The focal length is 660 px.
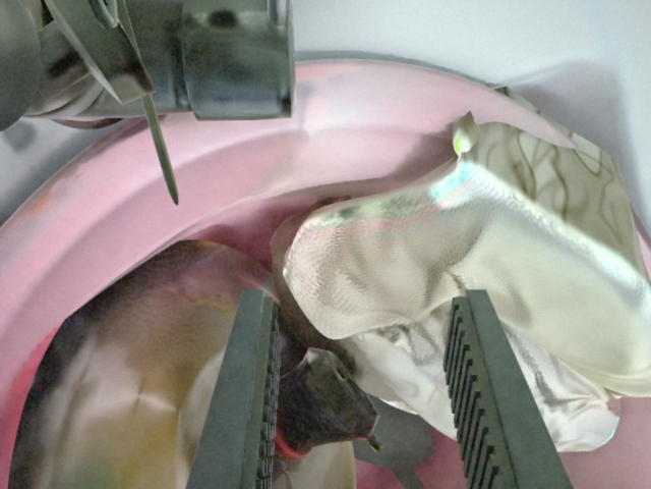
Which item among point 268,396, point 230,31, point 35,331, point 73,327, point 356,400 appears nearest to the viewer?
point 268,396

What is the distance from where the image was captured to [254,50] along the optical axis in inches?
7.54

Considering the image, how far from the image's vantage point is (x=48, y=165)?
10.32 inches

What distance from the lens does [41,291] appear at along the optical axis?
259 millimetres

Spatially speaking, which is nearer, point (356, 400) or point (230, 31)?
point (230, 31)

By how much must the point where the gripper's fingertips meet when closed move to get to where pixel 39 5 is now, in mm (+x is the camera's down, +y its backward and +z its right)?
(-76, -1, -76)

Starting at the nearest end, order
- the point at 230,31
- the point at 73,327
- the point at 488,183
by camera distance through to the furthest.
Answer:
the point at 230,31 → the point at 488,183 → the point at 73,327

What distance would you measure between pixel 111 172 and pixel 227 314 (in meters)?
0.116

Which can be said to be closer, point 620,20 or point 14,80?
point 14,80

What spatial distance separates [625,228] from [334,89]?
0.124 m

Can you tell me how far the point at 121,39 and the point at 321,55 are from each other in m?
0.148

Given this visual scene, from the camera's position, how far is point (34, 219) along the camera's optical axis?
0.246 m

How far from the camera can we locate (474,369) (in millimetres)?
131

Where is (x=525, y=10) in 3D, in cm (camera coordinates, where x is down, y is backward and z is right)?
(-9.7, -27.7, 8.3)

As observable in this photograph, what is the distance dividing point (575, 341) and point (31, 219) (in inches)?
8.40

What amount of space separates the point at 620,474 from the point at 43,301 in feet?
0.956

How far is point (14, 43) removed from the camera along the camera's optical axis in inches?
5.11

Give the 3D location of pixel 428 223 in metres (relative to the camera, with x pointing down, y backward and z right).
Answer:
(-0.008, -0.265, 0.041)

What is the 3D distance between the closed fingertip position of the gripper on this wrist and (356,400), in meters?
0.177

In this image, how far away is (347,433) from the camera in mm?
320

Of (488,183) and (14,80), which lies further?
(488,183)

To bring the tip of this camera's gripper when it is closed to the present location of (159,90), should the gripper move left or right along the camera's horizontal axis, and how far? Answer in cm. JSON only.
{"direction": "left", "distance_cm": 5.9}

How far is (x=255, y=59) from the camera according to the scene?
0.192 meters

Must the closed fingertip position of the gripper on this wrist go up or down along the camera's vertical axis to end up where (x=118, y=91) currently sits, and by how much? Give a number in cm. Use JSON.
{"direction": "up", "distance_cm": 5.3}

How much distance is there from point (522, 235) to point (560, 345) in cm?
5.3

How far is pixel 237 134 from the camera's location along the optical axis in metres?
0.255

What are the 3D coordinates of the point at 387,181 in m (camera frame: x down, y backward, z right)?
(-0.029, -0.311, 0.029)
